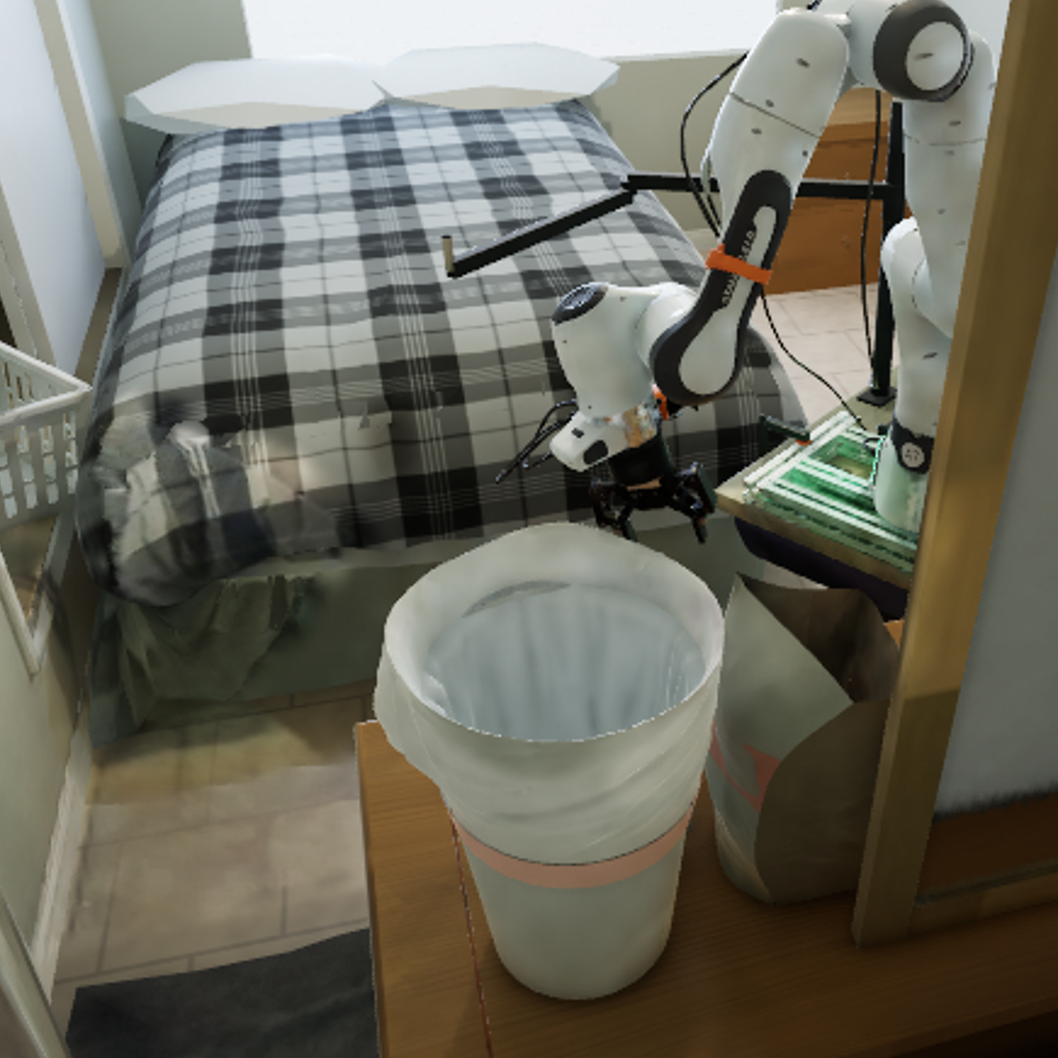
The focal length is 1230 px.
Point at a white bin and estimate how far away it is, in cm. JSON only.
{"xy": [636, 915], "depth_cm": 94.9}
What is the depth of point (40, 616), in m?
2.239
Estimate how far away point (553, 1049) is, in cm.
96.1
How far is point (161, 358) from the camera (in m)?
2.286
